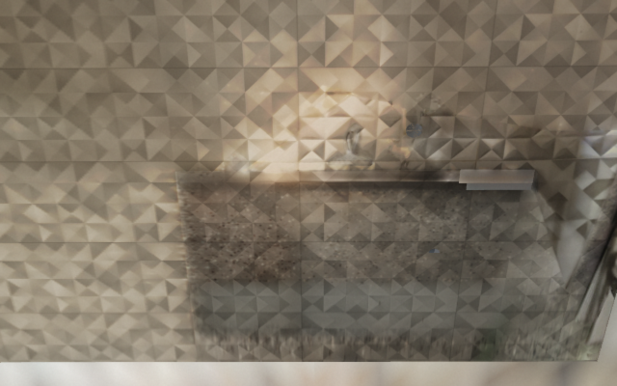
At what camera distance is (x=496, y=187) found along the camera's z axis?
2.64 m

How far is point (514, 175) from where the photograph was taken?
2.61 m

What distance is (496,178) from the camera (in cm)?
261.9

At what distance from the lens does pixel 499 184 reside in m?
2.63

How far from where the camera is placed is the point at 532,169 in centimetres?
259.9

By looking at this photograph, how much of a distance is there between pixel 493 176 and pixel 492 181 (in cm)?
2.3

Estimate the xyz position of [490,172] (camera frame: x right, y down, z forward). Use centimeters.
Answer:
(60.5, -6.9, 260.7)

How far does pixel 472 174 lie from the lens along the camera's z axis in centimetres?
261.1

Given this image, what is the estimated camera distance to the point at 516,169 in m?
2.60

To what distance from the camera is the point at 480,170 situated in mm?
2603

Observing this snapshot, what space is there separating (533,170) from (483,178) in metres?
0.17

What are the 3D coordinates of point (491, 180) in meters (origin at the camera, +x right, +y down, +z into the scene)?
(0.613, -0.040, 2.626)

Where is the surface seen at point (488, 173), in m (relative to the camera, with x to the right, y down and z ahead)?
(0.599, -0.066, 2.609)

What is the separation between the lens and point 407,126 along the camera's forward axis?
2512 mm
